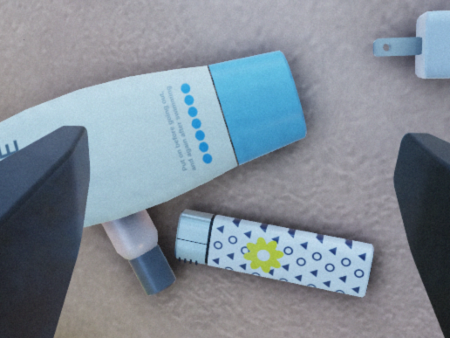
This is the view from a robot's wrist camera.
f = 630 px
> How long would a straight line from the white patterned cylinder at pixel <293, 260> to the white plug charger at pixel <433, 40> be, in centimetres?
10.5
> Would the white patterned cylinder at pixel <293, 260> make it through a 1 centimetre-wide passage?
no
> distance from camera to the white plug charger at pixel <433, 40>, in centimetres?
21.6
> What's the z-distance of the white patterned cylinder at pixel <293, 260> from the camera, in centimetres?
26.6
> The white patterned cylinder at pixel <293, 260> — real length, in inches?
3.3
